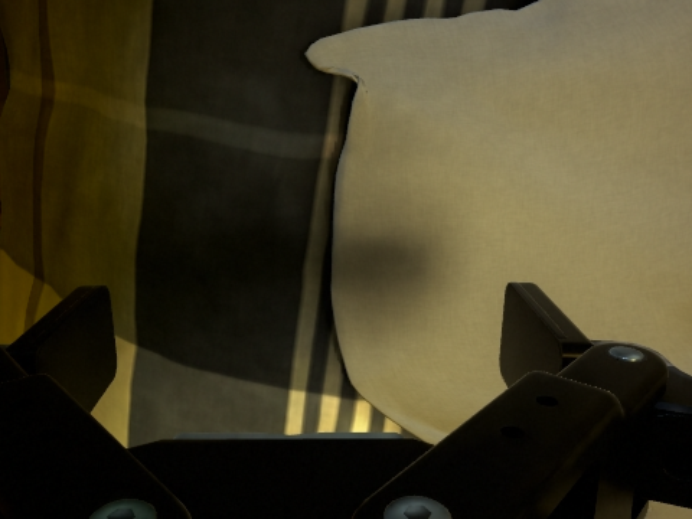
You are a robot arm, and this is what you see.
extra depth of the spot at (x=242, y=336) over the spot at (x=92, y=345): 3 in
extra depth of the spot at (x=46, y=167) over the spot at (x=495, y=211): 2 in
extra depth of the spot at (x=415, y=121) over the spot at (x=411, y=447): 4 in
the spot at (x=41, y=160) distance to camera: 10 in
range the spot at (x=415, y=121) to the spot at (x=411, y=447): 5 in
